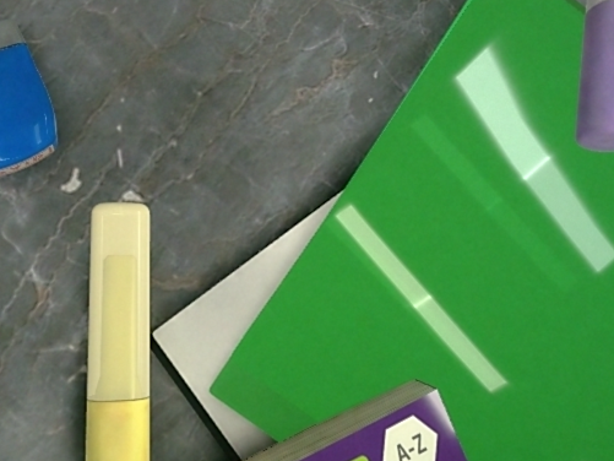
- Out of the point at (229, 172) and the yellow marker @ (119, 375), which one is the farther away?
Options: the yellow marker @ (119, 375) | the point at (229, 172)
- the point at (229, 172)
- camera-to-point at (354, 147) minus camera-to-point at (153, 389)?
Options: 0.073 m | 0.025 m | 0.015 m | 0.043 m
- 0.043 m
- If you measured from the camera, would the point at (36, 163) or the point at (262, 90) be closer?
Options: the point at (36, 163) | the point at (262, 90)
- the point at (36, 163)
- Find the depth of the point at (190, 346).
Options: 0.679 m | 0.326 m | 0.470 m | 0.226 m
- 0.226 m
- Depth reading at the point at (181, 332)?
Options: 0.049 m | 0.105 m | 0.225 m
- 0.225 m
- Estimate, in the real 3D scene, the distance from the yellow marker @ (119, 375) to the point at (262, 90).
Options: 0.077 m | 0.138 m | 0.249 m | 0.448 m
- 0.138 m
